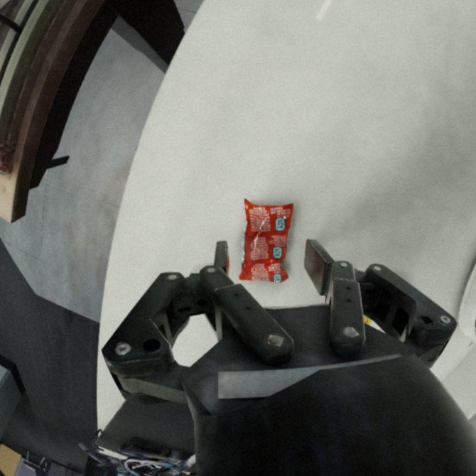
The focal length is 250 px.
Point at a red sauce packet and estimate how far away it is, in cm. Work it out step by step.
Position in the image: (256, 252)
Edge pixels: (240, 239), (287, 242)
Span in pixels = √((287 - 240)² + (242 - 239)²) = 47 px
Real span ≈ 3.4 cm
Distance = focal length × real span / span in pixels = 250 × 3.4 / 47 = 18.1 cm
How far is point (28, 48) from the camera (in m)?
0.115
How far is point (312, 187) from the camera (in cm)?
17.5
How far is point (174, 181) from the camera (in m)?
0.169
